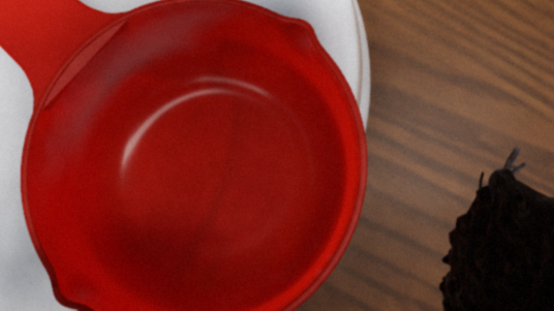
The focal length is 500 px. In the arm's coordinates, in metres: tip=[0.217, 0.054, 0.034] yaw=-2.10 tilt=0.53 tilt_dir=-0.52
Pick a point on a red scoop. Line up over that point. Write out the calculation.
Red scoop: at (167, 198)
Spot straight below the gripper: (197, 211)
Error right in the picture ≈ -0.007 m
Error up in the picture ≈ 0.003 m
Picture right, in the arm's axes = (cos(yaw), sin(yaw)) = (cos(-2.10), sin(-2.10)) = (-0.505, -0.863)
Picture up, in the arm's axes = (-sin(yaw), cos(yaw)) = (0.863, -0.505)
Move = error right × picture right + error up × picture up = -0.007 × (-0.505, -0.863) + 0.003 × (0.863, -0.505) = (0.006, 0.005) m
Target = tip + move = (0.217, 0.054) + (0.006, 0.005) = (0.223, 0.059) m
Distance to move = √(0.006² + 0.005²) = 0.008 m
Already lined up (within 0.02 m)? 0.008 < 0.02, so yes
